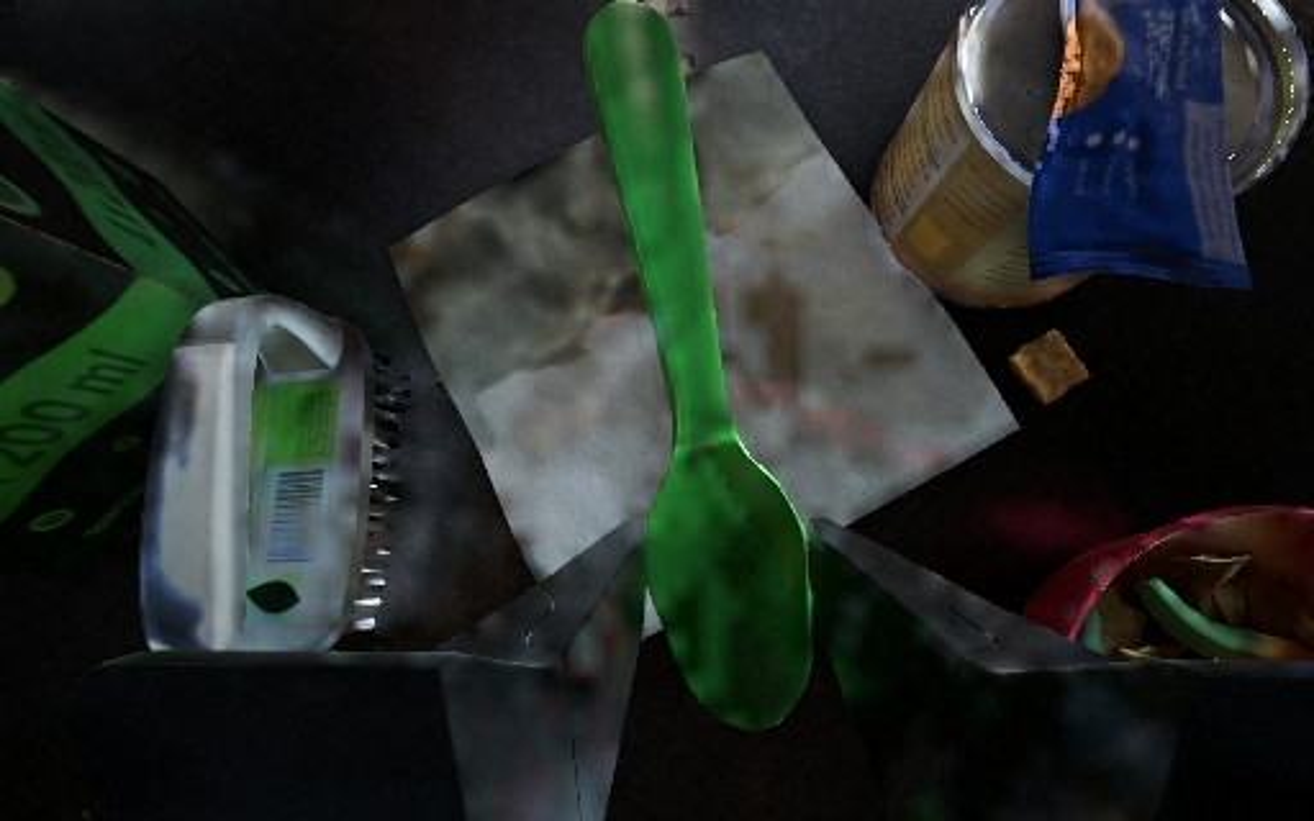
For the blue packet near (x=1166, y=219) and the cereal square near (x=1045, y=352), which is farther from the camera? Seen from the camera, of the blue packet near (x=1166, y=219) and the cereal square near (x=1045, y=352) the further one is the cereal square.
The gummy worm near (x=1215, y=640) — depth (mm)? The z-distance from the camera to the gummy worm near (x=1215, y=640) is 140mm.
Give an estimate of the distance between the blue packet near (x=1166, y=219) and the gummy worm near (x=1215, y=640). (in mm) Going straight from the blue packet near (x=1166, y=219) to the gummy worm near (x=1215, y=640) covers 114mm.
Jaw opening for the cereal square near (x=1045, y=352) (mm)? The cereal square near (x=1045, y=352) is roughly 21mm across.
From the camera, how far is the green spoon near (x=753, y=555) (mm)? The green spoon near (x=753, y=555) lies at roughly 109mm from the camera.
